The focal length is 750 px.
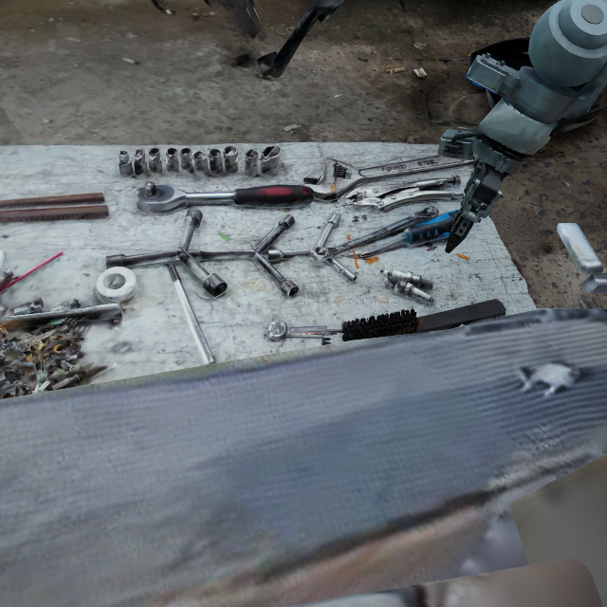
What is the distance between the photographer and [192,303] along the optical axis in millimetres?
1059

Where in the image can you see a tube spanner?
(113,311)

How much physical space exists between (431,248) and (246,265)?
282 mm

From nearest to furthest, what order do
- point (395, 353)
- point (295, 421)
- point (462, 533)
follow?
point (462, 533) < point (295, 421) < point (395, 353)

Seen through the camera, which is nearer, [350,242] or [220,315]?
[220,315]

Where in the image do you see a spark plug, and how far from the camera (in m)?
(427,285), 1.084 m

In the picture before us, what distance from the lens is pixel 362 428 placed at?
1.851 ft

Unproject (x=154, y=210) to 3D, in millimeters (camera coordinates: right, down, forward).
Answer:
(-230, -144, 1162)

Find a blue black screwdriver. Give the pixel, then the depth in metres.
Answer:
[443,221], 1.149 metres

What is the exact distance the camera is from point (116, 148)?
1269 mm

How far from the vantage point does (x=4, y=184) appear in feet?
3.943

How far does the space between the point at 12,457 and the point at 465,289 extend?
2.378 ft

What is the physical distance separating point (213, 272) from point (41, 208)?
28.7cm

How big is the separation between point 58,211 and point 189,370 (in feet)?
2.140

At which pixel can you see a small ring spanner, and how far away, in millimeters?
(308, 329), 1026 millimeters

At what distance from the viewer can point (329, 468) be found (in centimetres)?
54.5

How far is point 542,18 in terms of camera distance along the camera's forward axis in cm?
87.0

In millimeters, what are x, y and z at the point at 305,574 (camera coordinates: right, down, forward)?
(2, 181, 504)

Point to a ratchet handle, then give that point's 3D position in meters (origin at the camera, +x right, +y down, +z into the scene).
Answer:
(286, 196), at (-0.026, -0.167, 1.177)

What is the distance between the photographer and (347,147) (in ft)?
4.248

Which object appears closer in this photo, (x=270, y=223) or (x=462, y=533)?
(x=462, y=533)

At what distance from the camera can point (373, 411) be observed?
22.53 inches
